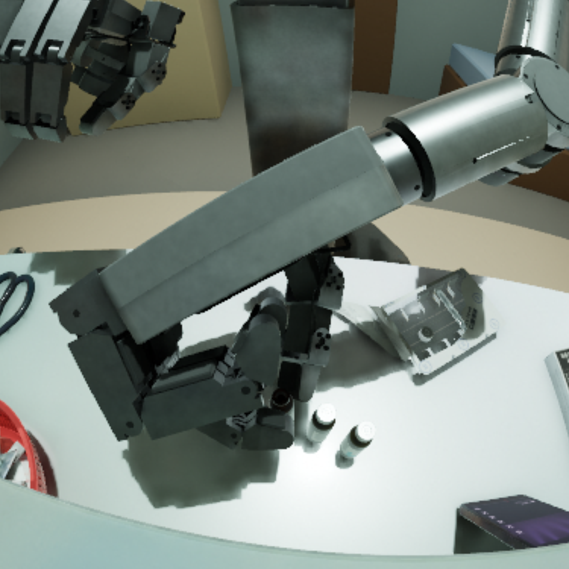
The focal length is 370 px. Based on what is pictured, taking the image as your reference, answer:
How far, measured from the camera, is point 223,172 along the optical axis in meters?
1.83

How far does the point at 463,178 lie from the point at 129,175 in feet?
6.55

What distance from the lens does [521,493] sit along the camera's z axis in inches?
10.04

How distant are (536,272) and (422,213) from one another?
0.62 m

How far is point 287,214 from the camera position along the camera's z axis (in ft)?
0.43

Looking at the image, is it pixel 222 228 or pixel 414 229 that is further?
pixel 414 229

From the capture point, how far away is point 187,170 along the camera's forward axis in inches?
72.75

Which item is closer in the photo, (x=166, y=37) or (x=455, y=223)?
(x=166, y=37)

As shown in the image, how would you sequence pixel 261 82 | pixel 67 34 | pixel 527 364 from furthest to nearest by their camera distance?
pixel 261 82
pixel 527 364
pixel 67 34

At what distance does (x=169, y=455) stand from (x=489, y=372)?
12.39 inches

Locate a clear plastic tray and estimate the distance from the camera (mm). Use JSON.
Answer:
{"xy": [418, 313], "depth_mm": 360}

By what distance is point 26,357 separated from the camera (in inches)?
12.79

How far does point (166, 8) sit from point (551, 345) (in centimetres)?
52.7

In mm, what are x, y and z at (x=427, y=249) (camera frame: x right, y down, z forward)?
(617, -166, 1526)

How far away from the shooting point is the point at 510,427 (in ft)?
0.96

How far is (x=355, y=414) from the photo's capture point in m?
0.30

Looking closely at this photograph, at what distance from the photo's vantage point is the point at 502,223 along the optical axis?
1668 millimetres

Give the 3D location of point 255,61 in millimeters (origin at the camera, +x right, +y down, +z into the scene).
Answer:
(-22, -282, 409)
